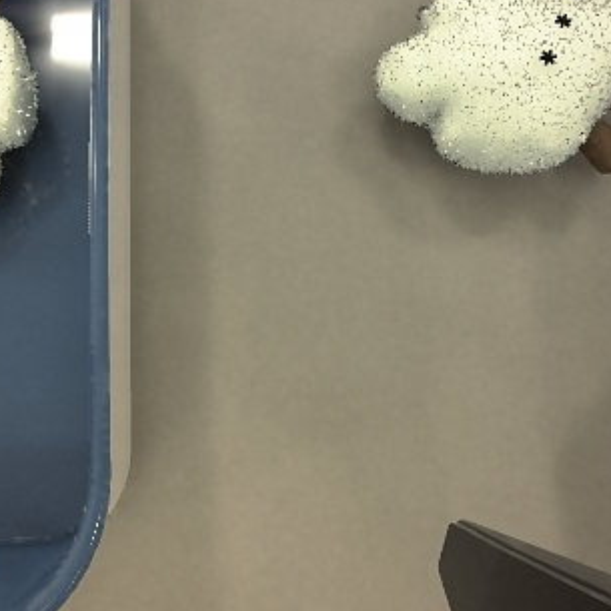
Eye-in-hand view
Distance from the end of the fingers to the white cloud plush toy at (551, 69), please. 20.8 cm
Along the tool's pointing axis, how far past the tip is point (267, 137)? 19.4 cm
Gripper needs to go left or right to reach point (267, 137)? Right
